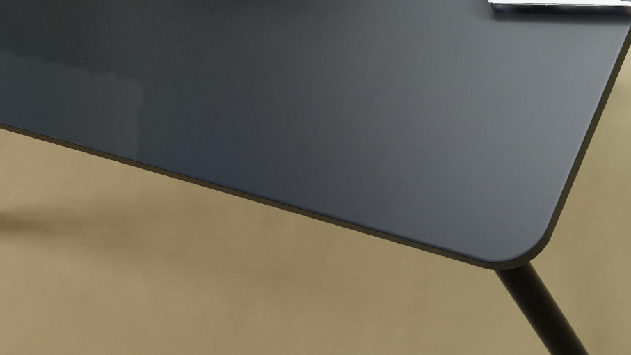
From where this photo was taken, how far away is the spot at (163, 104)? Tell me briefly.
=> About 1.96 m.
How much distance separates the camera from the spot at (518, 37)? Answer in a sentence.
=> It's 1.85 m away.
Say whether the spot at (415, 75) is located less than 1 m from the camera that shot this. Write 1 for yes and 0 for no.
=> 0
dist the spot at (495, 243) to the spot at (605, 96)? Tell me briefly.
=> Close to 0.18 m.
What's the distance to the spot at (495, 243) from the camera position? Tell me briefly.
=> Somewhere near 1.76 m.
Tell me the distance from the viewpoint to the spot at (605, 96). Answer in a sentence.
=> The depth is 1.80 m.
